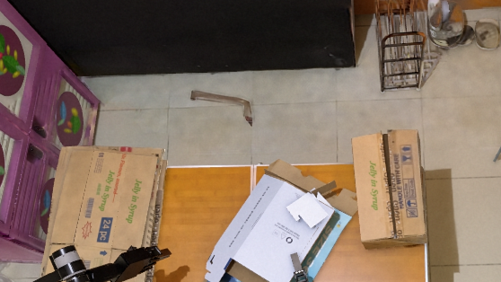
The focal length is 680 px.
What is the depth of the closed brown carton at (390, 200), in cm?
225.7
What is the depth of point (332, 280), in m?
2.299
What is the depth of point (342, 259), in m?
2.318
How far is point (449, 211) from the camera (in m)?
3.073
